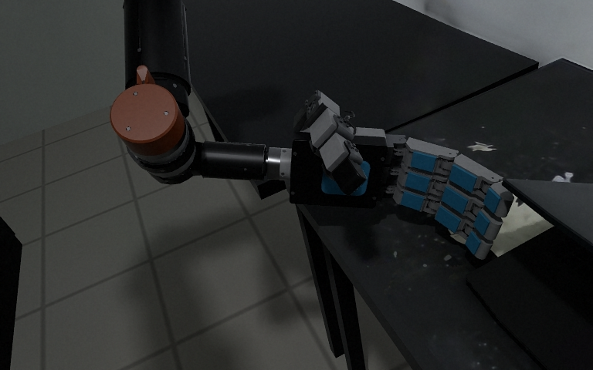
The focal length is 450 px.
**Question:** Kindly provide the distance between the point at (567, 355) and the point at (543, 233).
(A) 4.4 centimeters
(B) 8.4 centimeters
(C) 16.2 centimeters
**Answer:** C

**Question:** Kindly provide the distance between the point at (489, 290) and the point at (565, 241).
(A) 23.2 centimeters
(B) 12.0 centimeters
**Answer:** B

**Question:** Kindly provide the distance between the point at (311, 119) and the point at (317, 181).
(A) 5.8 centimeters
(B) 9.1 centimeters
**Answer:** B

**Question:** What's farther from the viewpoint: the point at (567, 355) or the point at (489, 290)?
(A) the point at (567, 355)
(B) the point at (489, 290)
**Answer:** B

**Question:** So how far away from us is the point at (317, 181) in this picture?
(A) 56.6 centimeters
(B) 28.1 centimeters
**Answer:** A

**Question:** distance camera the point at (543, 233)
(A) 121.4 centimeters
(B) 55.6 centimeters
(C) 11.6 centimeters
(D) 25.4 centimeters
**Answer:** B

